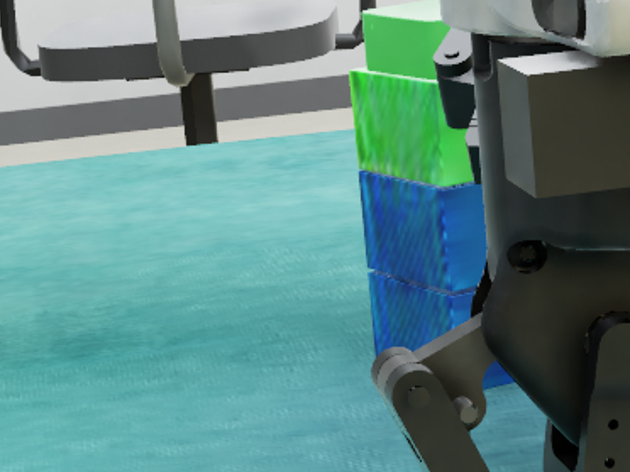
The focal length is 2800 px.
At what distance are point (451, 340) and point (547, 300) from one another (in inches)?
0.96

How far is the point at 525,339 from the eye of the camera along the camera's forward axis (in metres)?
0.634

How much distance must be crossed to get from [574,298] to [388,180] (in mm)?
418

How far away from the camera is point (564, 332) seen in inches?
25.01

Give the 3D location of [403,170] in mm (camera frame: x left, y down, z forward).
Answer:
(-33, -24, 1038)

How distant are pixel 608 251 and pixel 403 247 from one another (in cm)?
41.6

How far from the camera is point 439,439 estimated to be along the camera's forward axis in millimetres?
634

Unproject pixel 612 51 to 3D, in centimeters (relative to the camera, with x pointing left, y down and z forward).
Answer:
(-5.8, -3.6, 55.1)

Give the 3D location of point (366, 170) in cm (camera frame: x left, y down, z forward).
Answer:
(-2.0, -2.5, 106.3)

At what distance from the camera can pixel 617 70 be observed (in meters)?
0.557

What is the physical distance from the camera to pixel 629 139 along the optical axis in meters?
0.560

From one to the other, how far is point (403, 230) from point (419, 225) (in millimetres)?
12

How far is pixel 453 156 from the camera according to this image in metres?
1.015

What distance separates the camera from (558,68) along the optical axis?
1.832ft

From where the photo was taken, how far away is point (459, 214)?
1020 millimetres

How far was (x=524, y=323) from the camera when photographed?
63.3 centimetres
